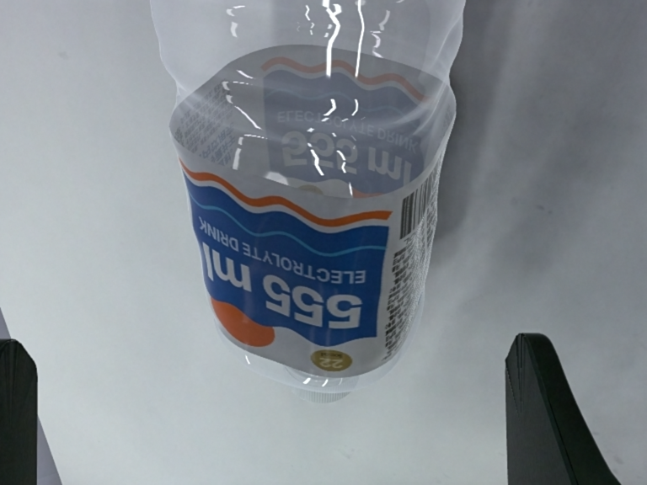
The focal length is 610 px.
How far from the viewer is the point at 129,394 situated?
1.418 ft

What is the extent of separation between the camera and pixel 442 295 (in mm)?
231

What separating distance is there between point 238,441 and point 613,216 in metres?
0.296

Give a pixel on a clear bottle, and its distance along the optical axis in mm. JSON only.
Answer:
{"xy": [300, 209], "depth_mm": 136}

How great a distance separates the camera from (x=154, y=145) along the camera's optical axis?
24.9cm

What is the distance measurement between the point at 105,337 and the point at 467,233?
0.879 ft

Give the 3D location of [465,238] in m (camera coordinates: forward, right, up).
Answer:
(0.209, 0.048, 0.001)

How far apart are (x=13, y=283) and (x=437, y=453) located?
28.6 centimetres

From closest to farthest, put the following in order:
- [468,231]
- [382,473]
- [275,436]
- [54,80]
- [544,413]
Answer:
1. [544,413]
2. [468,231]
3. [54,80]
4. [382,473]
5. [275,436]

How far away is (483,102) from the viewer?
174mm

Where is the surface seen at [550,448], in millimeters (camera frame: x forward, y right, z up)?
(96, 36, -32)

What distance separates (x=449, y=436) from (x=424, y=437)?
1.5 cm

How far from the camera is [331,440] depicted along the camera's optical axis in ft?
1.127

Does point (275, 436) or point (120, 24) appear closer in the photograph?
point (120, 24)

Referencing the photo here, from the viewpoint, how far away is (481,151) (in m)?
0.185

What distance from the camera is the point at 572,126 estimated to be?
0.168 m

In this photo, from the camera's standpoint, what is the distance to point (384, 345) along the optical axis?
0.171 metres

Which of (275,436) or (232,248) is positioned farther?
(275,436)
